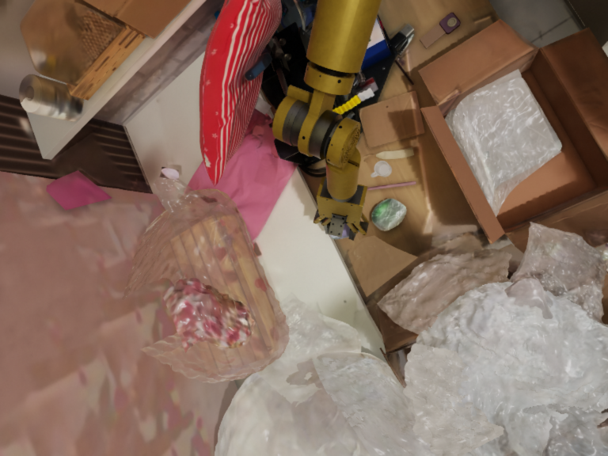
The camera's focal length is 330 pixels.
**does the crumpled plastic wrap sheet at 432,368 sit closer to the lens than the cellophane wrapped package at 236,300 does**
Yep

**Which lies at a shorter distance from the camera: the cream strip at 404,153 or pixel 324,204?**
Pixel 324,204

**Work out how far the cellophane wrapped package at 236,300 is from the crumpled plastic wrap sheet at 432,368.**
About 452 mm

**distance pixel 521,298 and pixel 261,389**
About 607 mm

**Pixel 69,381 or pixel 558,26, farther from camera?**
Pixel 558,26

